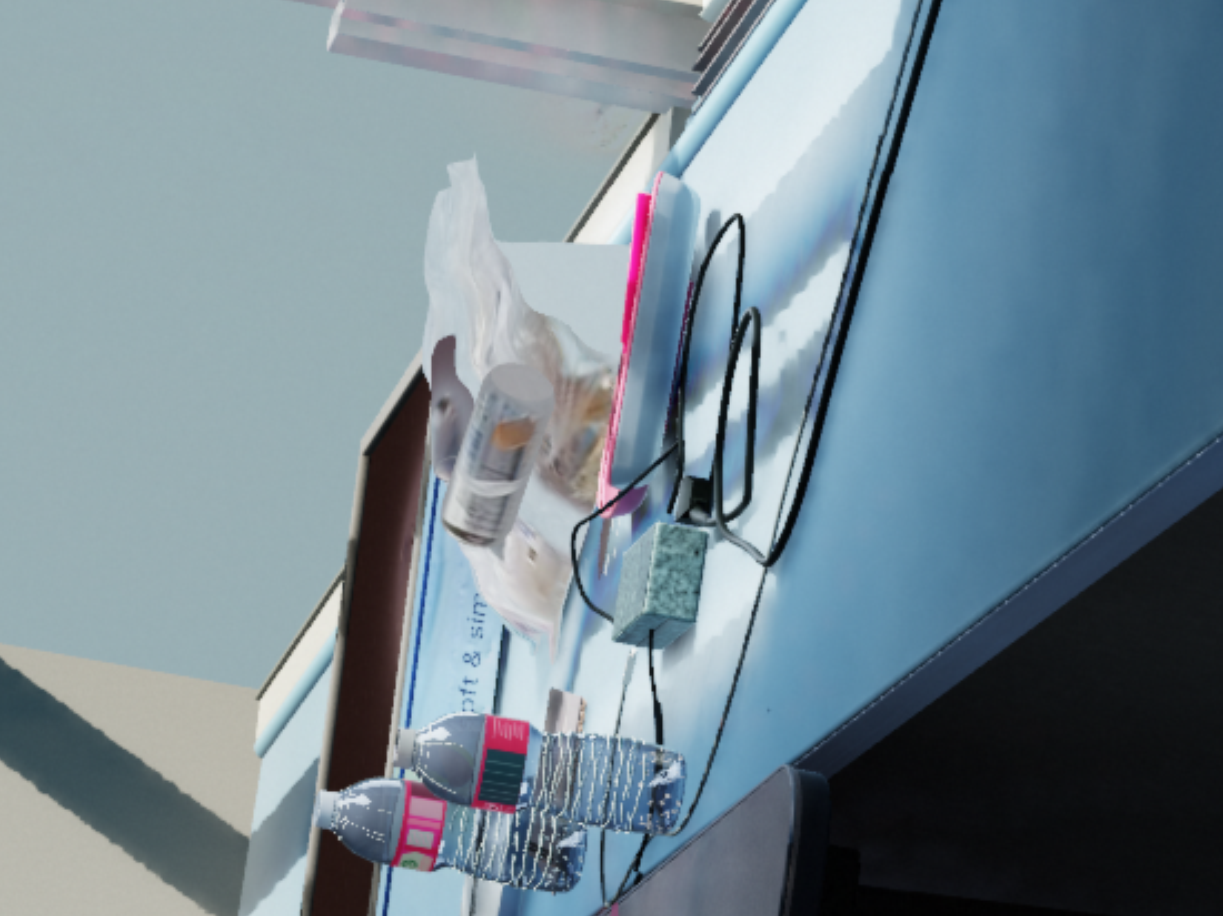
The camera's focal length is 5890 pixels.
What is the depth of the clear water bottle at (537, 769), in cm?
398.4
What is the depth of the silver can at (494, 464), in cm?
469.3
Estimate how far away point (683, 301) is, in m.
4.298
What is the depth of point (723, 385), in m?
3.997
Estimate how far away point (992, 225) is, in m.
3.359
